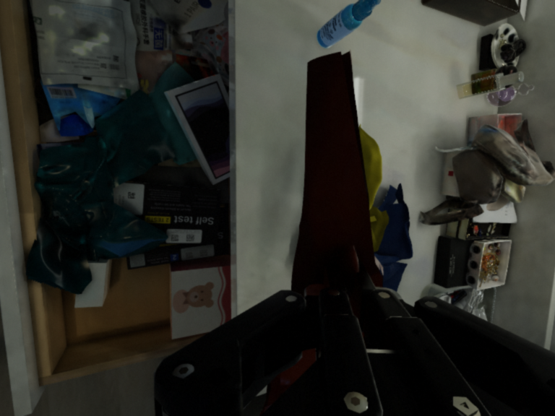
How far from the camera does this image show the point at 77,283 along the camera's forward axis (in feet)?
1.598

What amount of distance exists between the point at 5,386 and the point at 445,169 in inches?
64.91

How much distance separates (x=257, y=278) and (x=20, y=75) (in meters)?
0.435

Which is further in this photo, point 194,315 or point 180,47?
point 194,315

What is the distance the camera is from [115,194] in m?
0.508

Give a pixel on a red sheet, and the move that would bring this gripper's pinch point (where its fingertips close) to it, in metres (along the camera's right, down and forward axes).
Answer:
[332,221], offset (-0.010, -0.034, -0.027)

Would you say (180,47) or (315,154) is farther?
(180,47)

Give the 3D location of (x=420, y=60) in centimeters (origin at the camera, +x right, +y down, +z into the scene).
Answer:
(27.9, -28.7, 53.3)

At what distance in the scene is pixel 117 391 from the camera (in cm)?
131.4

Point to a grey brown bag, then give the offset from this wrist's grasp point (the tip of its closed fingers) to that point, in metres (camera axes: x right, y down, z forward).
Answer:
(527, 167), offset (0.381, -0.107, 0.274)

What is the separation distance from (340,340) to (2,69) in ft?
1.822

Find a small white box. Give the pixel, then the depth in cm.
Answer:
(101, 288), 50.4 cm

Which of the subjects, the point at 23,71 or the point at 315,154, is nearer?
the point at 315,154

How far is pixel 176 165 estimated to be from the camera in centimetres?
57.2

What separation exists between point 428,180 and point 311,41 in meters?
0.361

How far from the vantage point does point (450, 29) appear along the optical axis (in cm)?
55.2

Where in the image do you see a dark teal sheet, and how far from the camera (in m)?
(71, 185), 0.475 m

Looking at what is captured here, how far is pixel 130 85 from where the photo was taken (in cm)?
50.7

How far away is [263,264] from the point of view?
0.468 m

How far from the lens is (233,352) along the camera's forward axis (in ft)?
0.282

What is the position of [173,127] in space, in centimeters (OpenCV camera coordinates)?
(-18.3, -14.5, 54.2)
